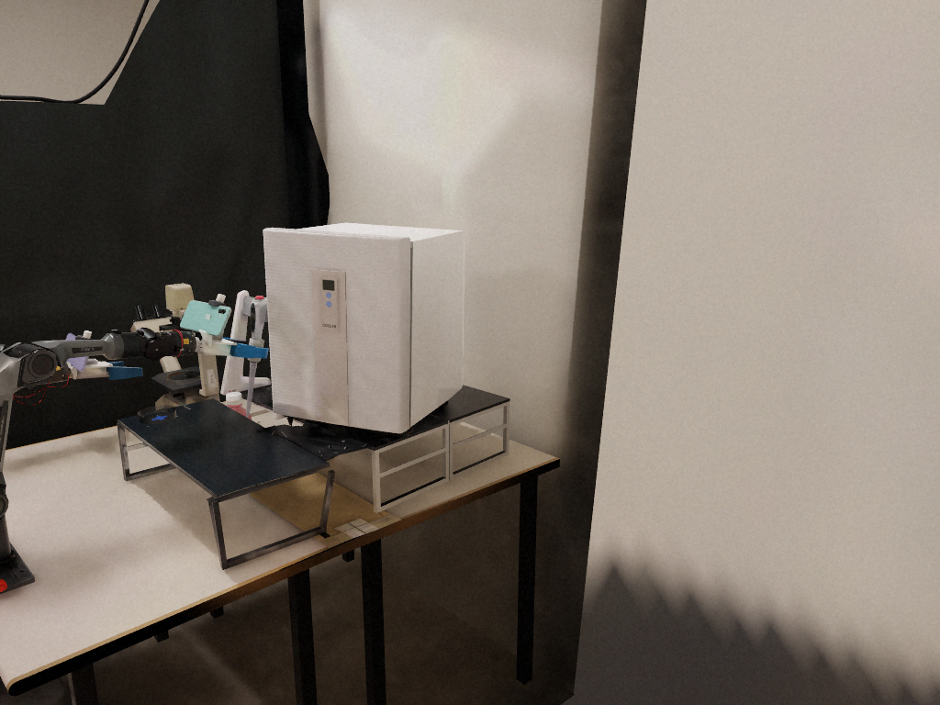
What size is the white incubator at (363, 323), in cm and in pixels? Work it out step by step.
True span ≈ 50.2 cm
Edges: (363, 223), (363, 430)
Apparent span = 430 − 223 = 207 px
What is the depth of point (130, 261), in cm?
232.4
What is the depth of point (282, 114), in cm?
253.2
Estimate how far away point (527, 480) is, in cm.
207.2
